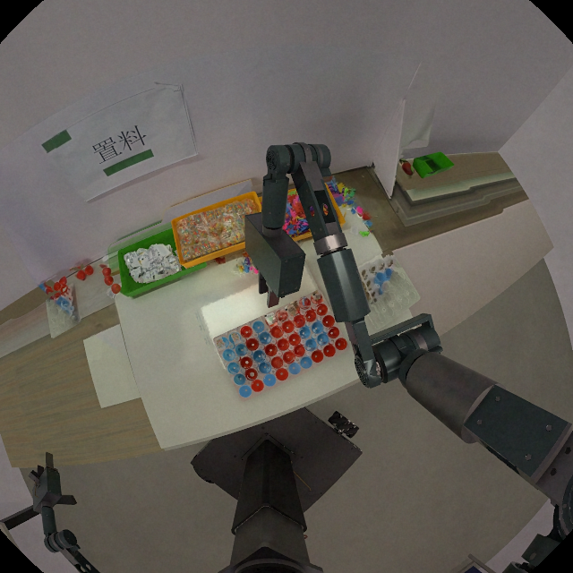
Prompt: Quick sanity check: the spot at [121, 382] more than 100 centimetres out from the camera? (yes/no)
Response: no

Prompt: How far back from the lens is the plastic capsule holder seen at [267, 389]? In centimeters, please.
Response: It's 57.8 centimetres away.

Prompt: Does the camera see the green tray seen at [131, 286] from a shorter distance than the partition board seen at [384, 158]? (yes/no)
Response: yes

Prompt: Estimate the distance that separates the plastic capsule holder seen at [267, 389] and the spot at [267, 560]. In centimeters, please.
Response: The distance is about 39.0 centimetres.

Prompt: From the camera's point of view, which is nearer: the spot at [305, 446] or the white sheet seen at [118, 384]?
Response: The white sheet seen at [118, 384] sits closer.

Prompt: I want to know how far the spot at [247, 269] is from the camera. In centimeters, please.
Response: Somewhere near 67.3 centimetres.

Prompt: The spot at [428, 328] is it farther from camera than the white plastic rack seen at [378, 284]? (yes/no)
Response: no

